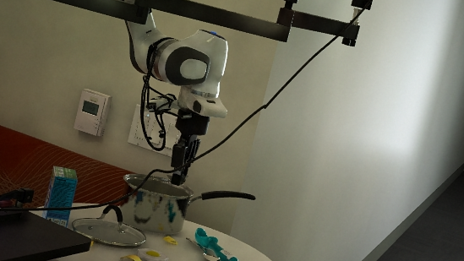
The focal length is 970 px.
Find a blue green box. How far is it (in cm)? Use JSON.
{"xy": [62, 196], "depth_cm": 211.6}
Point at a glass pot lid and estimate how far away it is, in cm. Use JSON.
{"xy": [130, 234], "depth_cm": 215.3}
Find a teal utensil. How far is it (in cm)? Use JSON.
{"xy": [223, 256], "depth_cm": 217.5}
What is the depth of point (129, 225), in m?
2.294
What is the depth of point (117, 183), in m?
2.526
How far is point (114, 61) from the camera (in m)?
2.681
